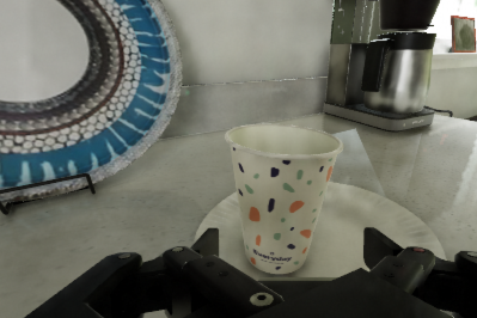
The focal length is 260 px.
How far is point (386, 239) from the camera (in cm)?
12.7
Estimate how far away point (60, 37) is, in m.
0.36
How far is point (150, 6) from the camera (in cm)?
42.9
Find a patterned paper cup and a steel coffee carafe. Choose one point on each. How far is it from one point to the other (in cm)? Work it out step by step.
Patterned paper cup: pixel (287, 165), depth ≈ 16.0 cm
Steel coffee carafe: pixel (387, 56), depth ≈ 58.9 cm
Difference across the image ≈ 36.4 cm
Depth difference = 58.9 - 16.0 = 42.9 cm
Total distance = √(difference across the image² + depth difference²) = √(36.4² + 42.9²) = 56.3 cm
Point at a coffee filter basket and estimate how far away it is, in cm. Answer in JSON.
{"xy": [410, 8], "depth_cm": 53.4}
